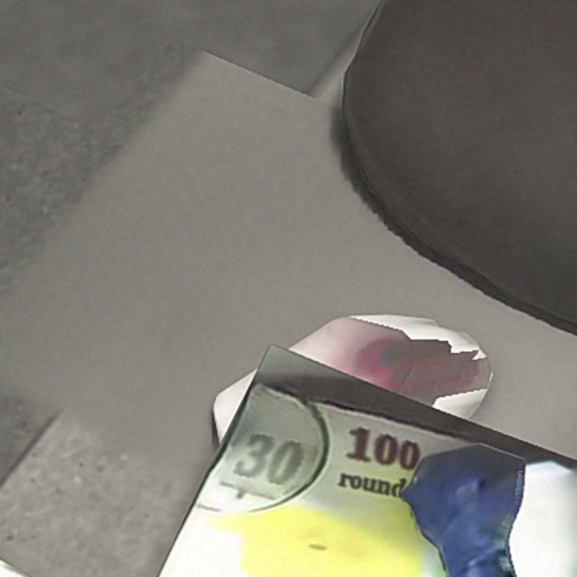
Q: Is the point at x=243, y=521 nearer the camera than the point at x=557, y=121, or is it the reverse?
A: point at x=243, y=521
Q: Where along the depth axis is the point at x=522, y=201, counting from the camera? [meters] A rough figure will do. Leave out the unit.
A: 1.5
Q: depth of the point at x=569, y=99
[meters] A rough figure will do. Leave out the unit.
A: 1.5
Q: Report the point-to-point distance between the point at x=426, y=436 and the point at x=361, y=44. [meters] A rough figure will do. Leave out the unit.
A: 0.4
